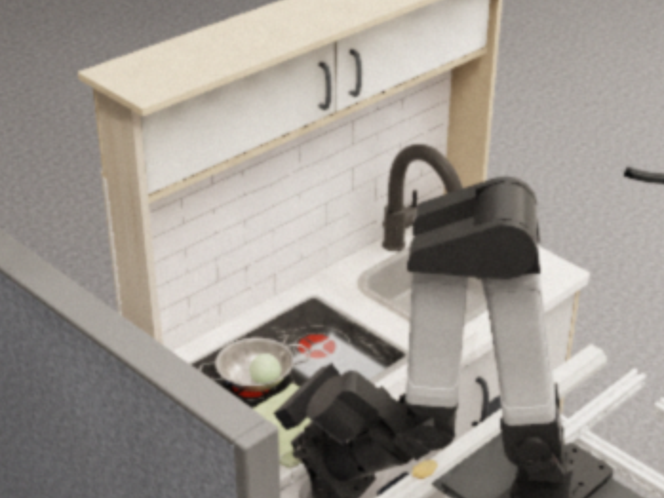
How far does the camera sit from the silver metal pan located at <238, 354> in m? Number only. 1.68
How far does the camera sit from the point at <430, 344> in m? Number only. 1.31
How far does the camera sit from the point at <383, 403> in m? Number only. 1.39
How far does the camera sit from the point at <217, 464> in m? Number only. 1.25
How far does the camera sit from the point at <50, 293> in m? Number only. 1.39
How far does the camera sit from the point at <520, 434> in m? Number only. 1.35
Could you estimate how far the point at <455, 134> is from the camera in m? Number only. 1.94
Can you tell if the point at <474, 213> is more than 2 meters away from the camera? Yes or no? no
